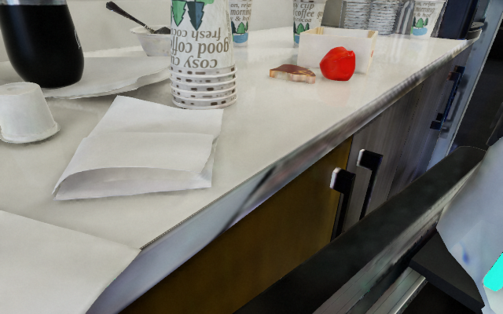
Find the true width of the red toy tomato.
1. 0.03 metres 2. 0.06 metres 3. 0.12 metres
2
Identify the one closer to the camera: the white small pod cup at (36, 117) or the cup at (189, 96).
1. the white small pod cup 2. the cup
1
Tell me the distance from the camera to the white folded paper at (181, 158).
1. 0.22 metres 2. 0.47 metres
1
